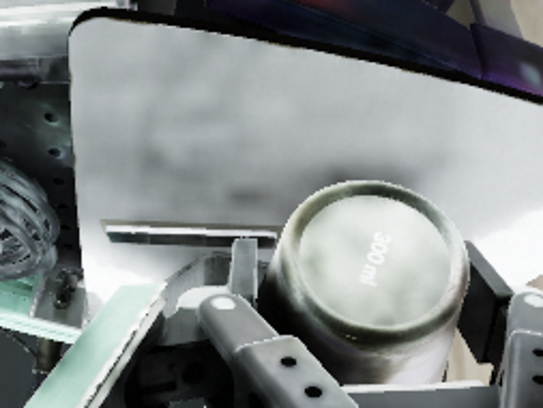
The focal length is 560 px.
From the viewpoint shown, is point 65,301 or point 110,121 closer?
point 110,121

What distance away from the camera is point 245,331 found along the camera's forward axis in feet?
0.36

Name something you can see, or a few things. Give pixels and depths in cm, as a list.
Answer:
- thin dark strip (265, 235): 18.2 cm

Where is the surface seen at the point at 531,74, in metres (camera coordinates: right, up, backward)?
(0.070, 0.035, -0.136)

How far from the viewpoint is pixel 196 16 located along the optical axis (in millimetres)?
162

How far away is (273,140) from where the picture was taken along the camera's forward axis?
0.14m

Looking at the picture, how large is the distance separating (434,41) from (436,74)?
19mm

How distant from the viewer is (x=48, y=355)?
1.511 ft

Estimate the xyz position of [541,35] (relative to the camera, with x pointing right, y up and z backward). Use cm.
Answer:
(27.5, 17.1, -50.2)

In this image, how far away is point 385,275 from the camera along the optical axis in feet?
0.44

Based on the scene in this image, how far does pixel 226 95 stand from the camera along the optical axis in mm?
124

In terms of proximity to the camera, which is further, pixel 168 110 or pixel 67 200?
pixel 67 200

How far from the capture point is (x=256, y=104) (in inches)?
4.98

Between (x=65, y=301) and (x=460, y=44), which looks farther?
(x=65, y=301)

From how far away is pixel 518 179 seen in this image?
0.519 feet

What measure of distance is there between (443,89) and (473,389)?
67 mm

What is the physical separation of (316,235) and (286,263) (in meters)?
0.01

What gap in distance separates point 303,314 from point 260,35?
0.206 ft
